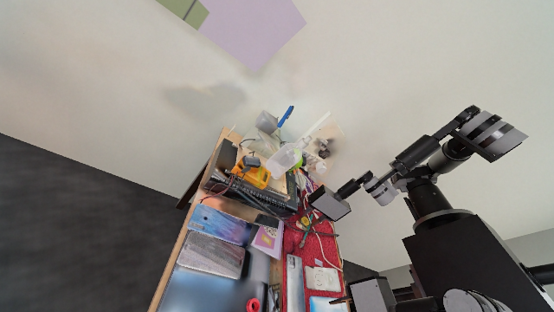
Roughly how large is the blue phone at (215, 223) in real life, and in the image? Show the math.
Real size ≈ 18.5 cm
Opposite edges: (191, 215), (250, 235)
Size in the image = √((250 − 191)² + (235 − 215)²) = 62 px
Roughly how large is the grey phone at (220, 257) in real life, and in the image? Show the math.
Real size ≈ 16.7 cm
Opposite edges: (182, 247), (242, 263)
Size in the image = √((242 − 182)² + (263 − 247)²) = 62 px
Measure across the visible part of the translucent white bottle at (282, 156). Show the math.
Real size ≈ 7.6 cm
Opposite edges: (277, 150), (291, 167)
Size in the image = √((291 − 277)² + (167 − 150)²) = 22 px
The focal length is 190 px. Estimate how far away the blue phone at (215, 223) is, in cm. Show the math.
Depth = focal length × real size / size in the image = 190 × 18.5 / 62 = 56.7 cm
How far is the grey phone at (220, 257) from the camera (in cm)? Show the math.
Depth = focal length × real size / size in the image = 190 × 16.7 / 62 = 51.2 cm
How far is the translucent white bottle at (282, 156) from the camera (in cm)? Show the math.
Depth = focal length × real size / size in the image = 190 × 7.6 / 22 = 65.6 cm
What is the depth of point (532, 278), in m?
0.509
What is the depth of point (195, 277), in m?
0.449
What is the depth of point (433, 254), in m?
0.660
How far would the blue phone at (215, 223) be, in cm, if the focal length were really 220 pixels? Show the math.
Depth = focal length × real size / size in the image = 220 × 18.5 / 62 = 65.6 cm
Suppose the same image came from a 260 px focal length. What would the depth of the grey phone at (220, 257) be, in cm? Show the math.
Depth = focal length × real size / size in the image = 260 × 16.7 / 62 = 70.0 cm
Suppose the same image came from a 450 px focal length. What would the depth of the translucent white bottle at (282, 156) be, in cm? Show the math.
Depth = focal length × real size / size in the image = 450 × 7.6 / 22 = 155.5 cm
